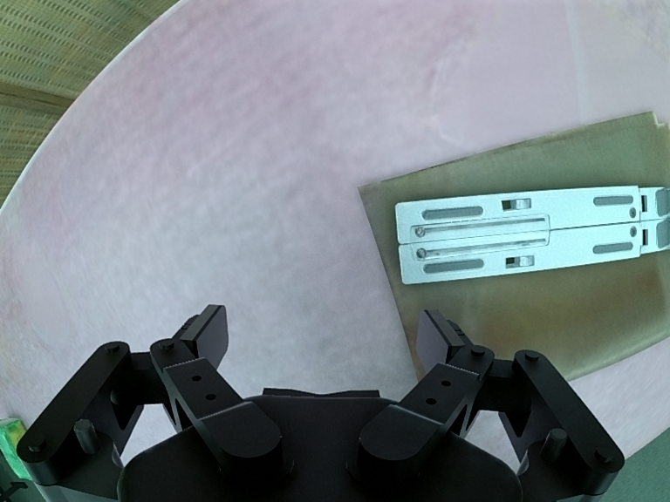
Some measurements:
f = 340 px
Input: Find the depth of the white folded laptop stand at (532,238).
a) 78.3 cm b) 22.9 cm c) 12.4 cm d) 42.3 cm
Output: b) 22.9 cm
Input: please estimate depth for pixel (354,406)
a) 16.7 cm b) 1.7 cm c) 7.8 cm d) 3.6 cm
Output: c) 7.8 cm
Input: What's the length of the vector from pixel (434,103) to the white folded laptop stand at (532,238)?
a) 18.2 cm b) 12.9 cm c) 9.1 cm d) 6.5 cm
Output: b) 12.9 cm
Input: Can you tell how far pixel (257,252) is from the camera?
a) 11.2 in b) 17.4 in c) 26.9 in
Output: a) 11.2 in
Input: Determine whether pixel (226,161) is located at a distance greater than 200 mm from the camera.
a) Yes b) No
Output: a) Yes
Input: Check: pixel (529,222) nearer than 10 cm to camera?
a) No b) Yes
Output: a) No
